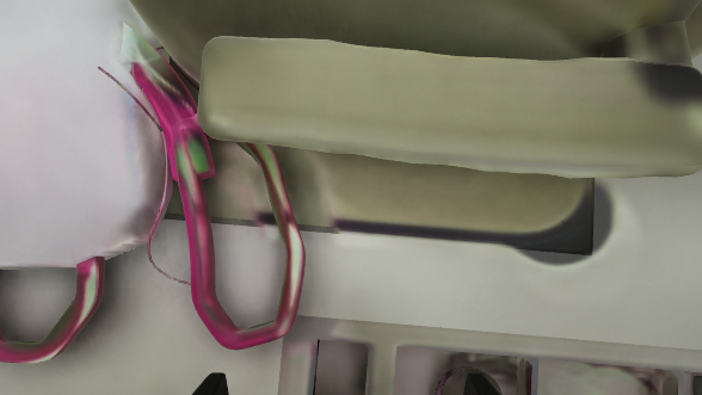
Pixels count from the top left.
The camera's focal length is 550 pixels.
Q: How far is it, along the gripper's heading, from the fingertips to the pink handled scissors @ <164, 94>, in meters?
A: 0.083
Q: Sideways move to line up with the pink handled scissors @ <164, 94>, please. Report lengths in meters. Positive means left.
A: 0.056
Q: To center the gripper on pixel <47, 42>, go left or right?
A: left
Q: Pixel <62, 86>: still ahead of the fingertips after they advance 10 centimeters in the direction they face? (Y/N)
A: N.
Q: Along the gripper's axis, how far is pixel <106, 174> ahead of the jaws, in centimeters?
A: 6.6
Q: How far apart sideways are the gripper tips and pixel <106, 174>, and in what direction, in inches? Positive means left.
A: 2.8
